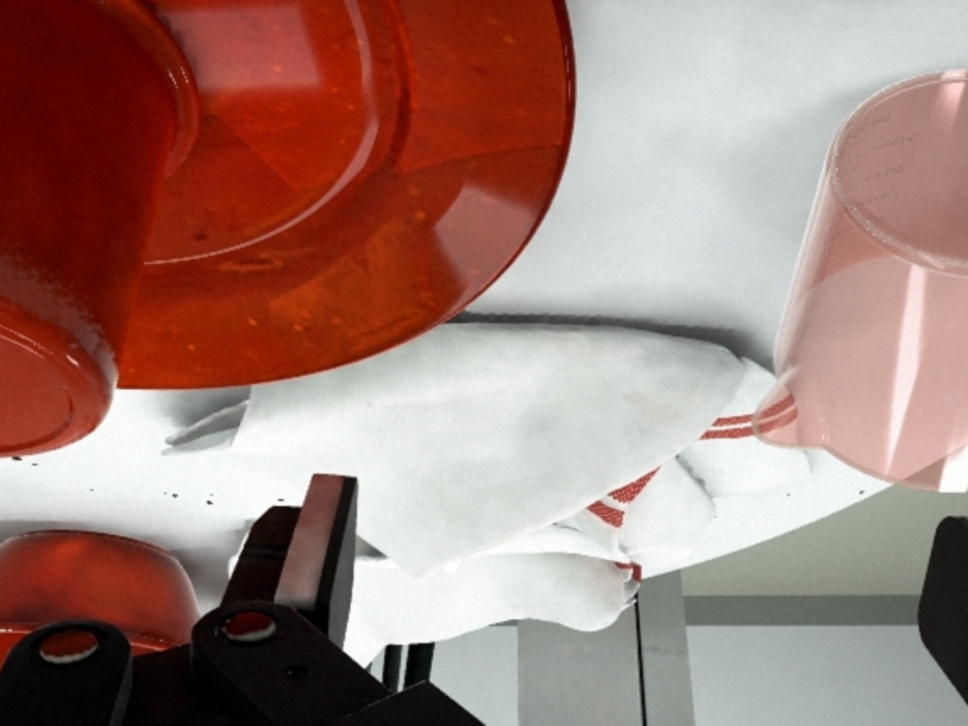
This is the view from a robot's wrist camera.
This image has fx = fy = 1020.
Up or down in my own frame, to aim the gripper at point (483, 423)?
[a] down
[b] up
a
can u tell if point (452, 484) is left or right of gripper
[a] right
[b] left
b
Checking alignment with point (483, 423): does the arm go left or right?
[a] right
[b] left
b
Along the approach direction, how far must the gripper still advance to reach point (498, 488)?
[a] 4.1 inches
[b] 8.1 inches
b
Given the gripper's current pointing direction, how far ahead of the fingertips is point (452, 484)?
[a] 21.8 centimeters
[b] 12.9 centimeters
a
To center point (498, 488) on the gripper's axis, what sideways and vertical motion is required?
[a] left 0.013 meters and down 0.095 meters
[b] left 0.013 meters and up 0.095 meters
a
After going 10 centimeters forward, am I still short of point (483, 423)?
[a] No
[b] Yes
b
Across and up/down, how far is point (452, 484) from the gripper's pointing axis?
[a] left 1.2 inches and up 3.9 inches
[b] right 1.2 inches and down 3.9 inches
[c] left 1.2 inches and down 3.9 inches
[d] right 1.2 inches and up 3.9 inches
c
